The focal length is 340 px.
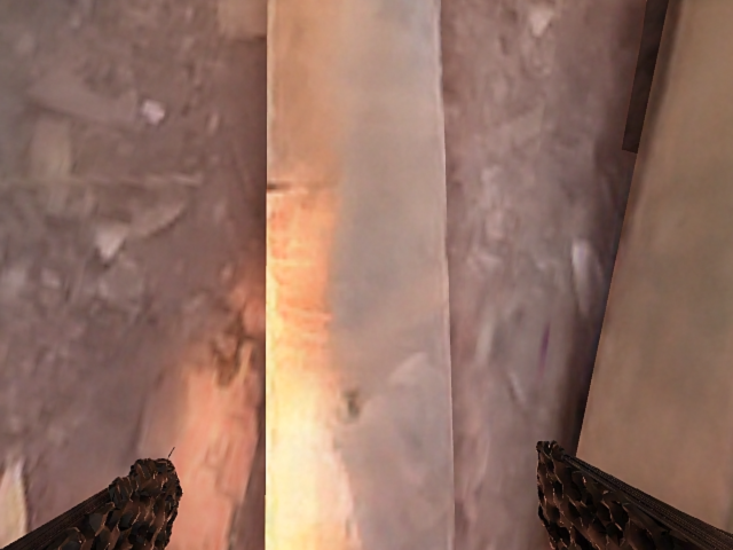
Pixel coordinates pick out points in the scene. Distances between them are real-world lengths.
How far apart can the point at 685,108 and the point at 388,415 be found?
14.4cm

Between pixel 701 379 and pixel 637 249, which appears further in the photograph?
pixel 637 249

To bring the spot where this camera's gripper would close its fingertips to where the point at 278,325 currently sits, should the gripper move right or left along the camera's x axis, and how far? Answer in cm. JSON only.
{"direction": "left", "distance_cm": 2.6}

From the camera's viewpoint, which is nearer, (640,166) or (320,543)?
(320,543)

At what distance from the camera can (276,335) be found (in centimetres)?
10.8

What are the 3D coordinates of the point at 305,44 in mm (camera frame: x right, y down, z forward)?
(-21, -79, 117)

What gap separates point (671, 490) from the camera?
0.314ft

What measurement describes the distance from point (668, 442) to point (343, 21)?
16.8cm

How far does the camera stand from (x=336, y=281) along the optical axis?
0.112m

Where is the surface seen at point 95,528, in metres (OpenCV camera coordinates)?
(-0.048, 0.045, 0.060)

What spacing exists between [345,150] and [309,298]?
0.051 m

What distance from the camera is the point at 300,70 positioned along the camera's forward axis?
0.379ft

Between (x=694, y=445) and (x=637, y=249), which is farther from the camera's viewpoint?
(x=637, y=249)

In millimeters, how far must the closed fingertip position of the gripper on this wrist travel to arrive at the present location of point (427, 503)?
38

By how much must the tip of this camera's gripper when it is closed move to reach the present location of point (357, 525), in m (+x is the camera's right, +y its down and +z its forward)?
(-0.001, 0.027, 0.019)

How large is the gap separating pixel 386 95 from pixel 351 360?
9.1 centimetres

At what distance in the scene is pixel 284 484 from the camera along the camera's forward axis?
10.5cm

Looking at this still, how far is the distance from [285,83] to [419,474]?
0.136 meters

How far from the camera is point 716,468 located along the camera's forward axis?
3.48 inches

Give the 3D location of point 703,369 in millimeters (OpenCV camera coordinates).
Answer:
(94, 26, 95)

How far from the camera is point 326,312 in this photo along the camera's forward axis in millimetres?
111

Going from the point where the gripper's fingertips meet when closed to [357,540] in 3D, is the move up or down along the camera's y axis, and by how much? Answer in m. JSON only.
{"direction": "down", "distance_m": 0.032}

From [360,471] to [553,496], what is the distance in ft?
0.179

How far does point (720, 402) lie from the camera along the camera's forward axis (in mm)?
90

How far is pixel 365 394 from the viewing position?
0.361 feet
